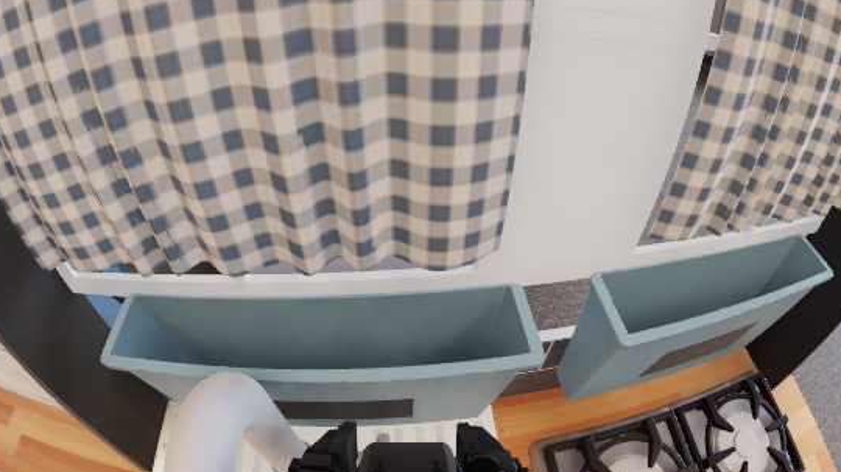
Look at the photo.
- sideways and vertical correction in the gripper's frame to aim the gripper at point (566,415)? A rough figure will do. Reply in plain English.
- The sideways and vertical offset from the gripper's axis to point (566,415) is 6 inches right and 3 inches down.
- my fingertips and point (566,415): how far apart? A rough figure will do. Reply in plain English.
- The gap from the gripper tips to point (566,415) is around 9 inches.
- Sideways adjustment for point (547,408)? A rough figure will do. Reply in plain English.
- The horizontal offset in the image from the tool tip to point (547,408) is 5 inches right.
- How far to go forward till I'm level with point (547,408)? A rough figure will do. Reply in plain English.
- Only counting the approach direction, point (547,408) is forward of the fingertip plane by 6 inches.
